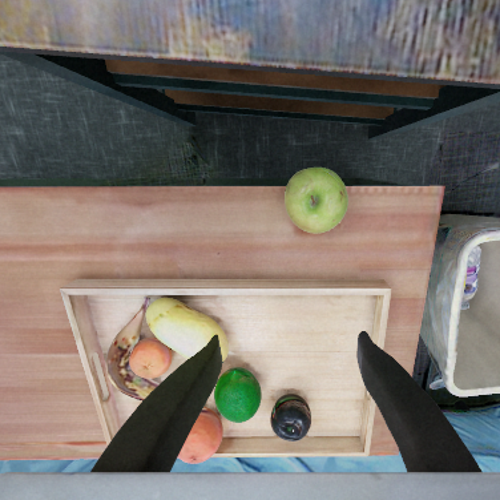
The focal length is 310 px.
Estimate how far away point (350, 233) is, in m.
0.394
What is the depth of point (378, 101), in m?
0.424
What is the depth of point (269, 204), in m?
0.379
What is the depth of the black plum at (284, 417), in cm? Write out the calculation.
Actual size ≈ 5.9 cm
Edge pixels: (270, 417), (310, 417)
Size in pixels = 310 − 270 = 40 px
Depth = focal length × actual size / size in pixels = 310 × 5.9 / 40 = 45.7 cm
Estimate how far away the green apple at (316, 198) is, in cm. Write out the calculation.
Actual size ≈ 6.8 cm
Edge pixels: (316, 167), (316, 234)
Size in pixels = 234 − 167 = 67 px
Depth = focal length × actual size / size in pixels = 310 × 6.8 / 67 = 31.5 cm
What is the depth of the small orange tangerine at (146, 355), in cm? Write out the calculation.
Actual size ≈ 5.3 cm
Edge pixels: (134, 346), (166, 371)
Size in pixels = √((166 − 134)² + (371 − 346)²) = 41 px
Depth = focal length × actual size / size in pixels = 310 × 5.3 / 41 = 40.1 cm
